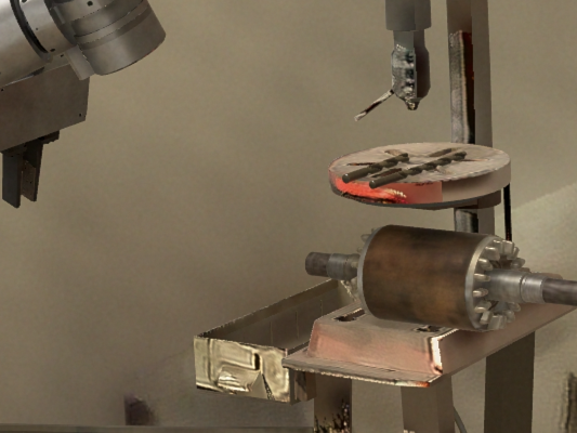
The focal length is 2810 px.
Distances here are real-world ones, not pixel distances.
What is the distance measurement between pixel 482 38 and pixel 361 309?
33.6cm

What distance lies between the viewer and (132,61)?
2.516 meters

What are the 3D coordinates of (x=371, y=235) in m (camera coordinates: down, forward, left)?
(0.021, 3.108, -0.092)

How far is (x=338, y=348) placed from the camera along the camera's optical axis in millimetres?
3131

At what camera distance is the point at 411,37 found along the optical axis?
3060 millimetres

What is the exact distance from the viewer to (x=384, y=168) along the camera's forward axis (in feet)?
10.140

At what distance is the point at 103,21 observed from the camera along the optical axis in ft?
8.222

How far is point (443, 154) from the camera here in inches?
124.62

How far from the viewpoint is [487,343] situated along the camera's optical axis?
3134mm

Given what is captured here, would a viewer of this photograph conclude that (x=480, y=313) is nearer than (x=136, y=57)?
No

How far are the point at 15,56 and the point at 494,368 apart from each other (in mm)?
1037

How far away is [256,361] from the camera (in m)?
3.198

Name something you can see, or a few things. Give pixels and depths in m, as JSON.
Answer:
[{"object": "brown motor rotor", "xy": [430, 258], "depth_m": 3.047}]

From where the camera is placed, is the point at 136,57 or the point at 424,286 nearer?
the point at 136,57

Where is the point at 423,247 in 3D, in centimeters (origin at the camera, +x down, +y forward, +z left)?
(3.4, 306.0, -14.7)

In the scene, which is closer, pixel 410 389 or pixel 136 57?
pixel 136 57

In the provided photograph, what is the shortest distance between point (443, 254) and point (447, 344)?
0.102 meters

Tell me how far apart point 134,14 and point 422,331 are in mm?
723
